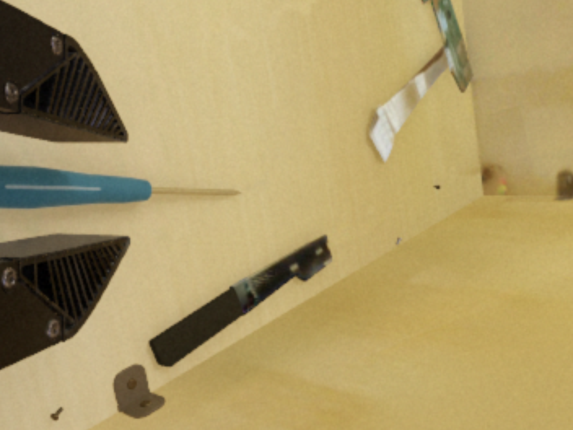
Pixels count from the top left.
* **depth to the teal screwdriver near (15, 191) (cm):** 19
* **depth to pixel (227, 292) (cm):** 28
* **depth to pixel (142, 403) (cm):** 24
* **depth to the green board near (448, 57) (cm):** 44
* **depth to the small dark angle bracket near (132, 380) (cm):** 24
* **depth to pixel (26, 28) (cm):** 13
